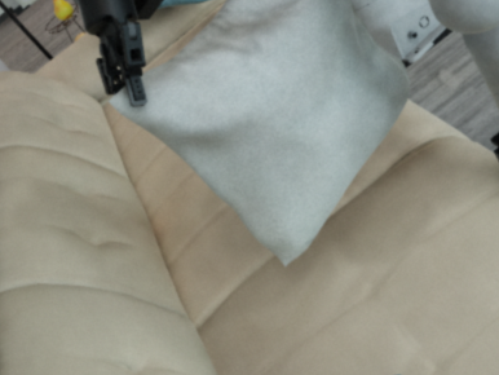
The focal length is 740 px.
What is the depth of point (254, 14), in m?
1.081
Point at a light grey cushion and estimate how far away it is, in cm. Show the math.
Pixel: (309, 58)
Edge pixels: (203, 180), (355, 10)
Span in pixels = √((355 − 203)² + (180 − 10)²) = 228 px
True span ≈ 34.5 cm
Depth = focal length × true span ÷ span in pixels = 740 × 34.5 ÷ 228 = 112.0 cm
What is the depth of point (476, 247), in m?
1.067
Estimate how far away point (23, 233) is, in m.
1.377
